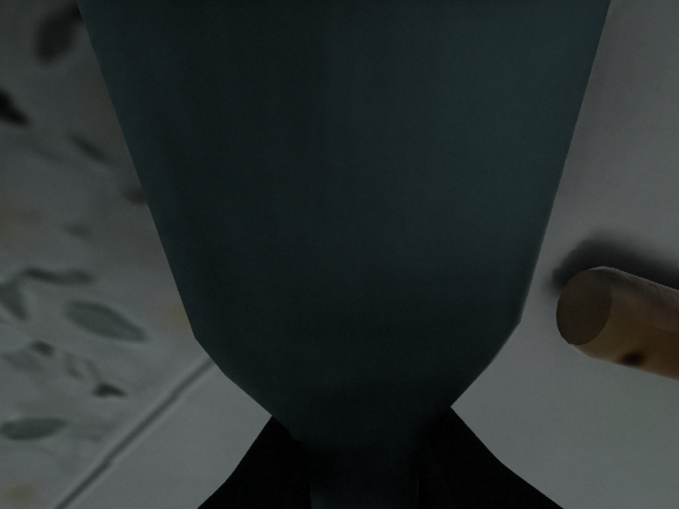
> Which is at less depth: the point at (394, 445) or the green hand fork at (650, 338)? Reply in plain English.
The point at (394, 445), by the look of it.
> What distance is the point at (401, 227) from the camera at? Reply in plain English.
Roughly 6.2 centimetres from the viewpoint.
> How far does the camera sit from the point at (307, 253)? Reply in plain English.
It's roughly 6.4 centimetres from the lens.
